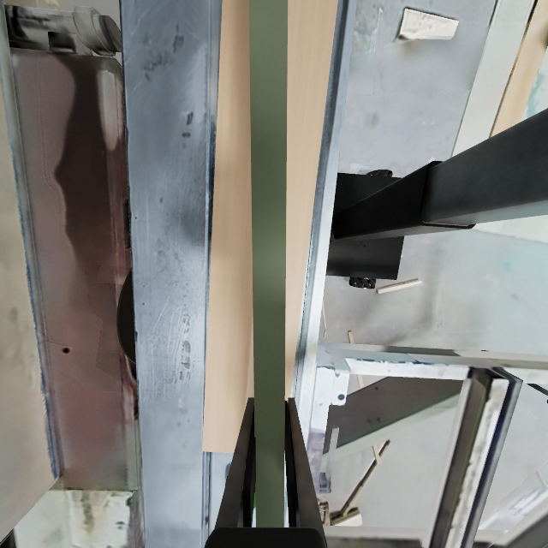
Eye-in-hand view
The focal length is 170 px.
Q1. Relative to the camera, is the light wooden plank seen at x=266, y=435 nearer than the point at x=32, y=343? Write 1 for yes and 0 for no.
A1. 1

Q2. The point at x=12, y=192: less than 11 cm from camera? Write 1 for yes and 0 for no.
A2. 0

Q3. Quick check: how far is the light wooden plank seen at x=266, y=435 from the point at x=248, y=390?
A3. 29.2 cm

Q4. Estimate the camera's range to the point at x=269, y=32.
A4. 6.6 cm

